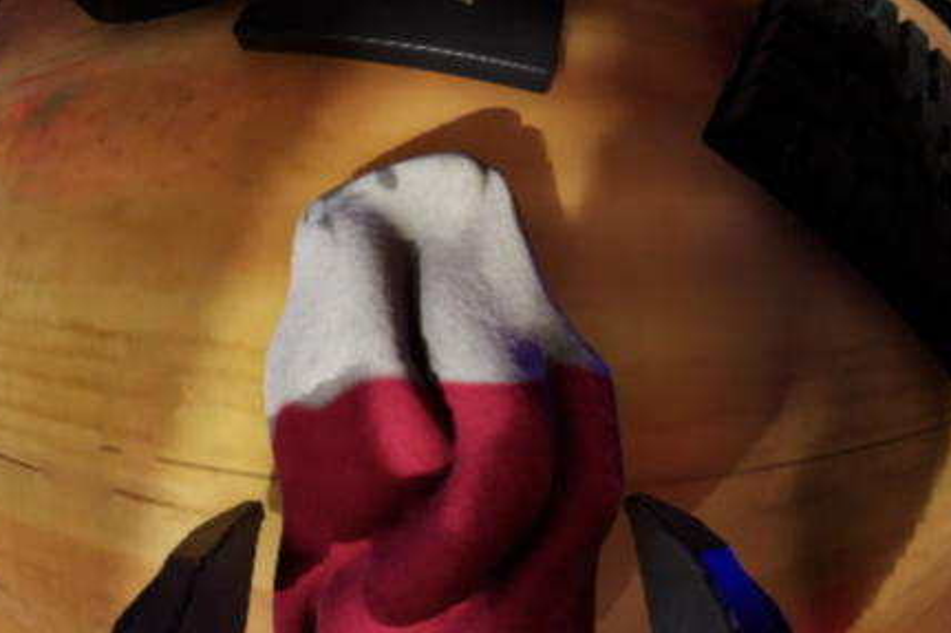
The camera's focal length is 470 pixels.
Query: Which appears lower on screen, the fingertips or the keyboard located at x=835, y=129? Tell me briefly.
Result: The fingertips are lower in the picture.
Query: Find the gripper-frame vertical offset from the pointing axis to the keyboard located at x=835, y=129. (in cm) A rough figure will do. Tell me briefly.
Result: Offset is 9 cm up.
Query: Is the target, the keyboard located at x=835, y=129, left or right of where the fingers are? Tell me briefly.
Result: Hmm, right.
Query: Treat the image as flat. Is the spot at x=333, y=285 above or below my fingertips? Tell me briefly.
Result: In the image, the spot at x=333, y=285 is above the fingertips.
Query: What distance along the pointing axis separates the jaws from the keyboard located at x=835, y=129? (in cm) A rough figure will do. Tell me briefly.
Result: 4 cm.
